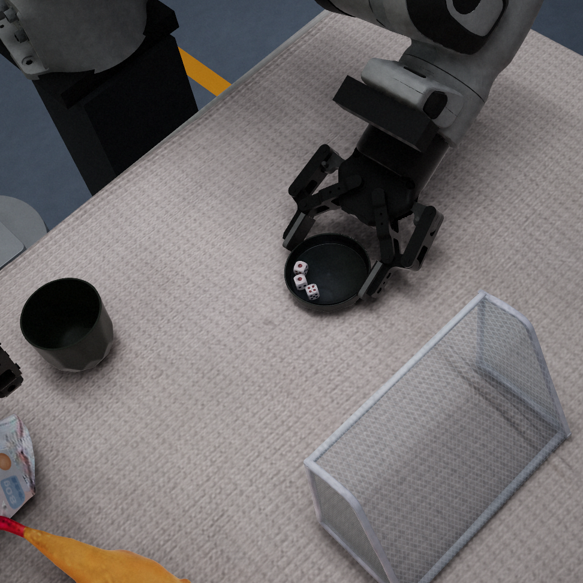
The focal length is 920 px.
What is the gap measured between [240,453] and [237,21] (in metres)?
1.56

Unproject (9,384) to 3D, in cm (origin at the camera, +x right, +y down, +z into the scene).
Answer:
(-20.6, 6.8, 67.4)

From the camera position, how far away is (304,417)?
2.669 feet

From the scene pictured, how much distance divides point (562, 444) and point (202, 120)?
0.52 metres

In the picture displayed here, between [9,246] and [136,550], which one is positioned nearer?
[136,550]

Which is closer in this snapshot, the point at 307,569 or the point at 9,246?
the point at 307,569

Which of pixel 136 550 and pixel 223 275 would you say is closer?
pixel 136 550

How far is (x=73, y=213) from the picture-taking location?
3.201 ft

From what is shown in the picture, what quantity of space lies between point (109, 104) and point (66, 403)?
0.40 metres

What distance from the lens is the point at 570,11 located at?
2026mm

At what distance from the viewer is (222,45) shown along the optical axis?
2123 mm

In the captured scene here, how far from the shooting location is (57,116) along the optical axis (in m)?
1.19

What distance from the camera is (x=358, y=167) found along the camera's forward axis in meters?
0.86

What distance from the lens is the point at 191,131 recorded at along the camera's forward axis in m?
1.01

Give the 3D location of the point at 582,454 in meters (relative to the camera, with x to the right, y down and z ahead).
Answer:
(0.240, 0.134, 0.761)

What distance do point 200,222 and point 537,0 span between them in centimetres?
38.4

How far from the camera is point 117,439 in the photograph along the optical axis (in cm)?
82.8
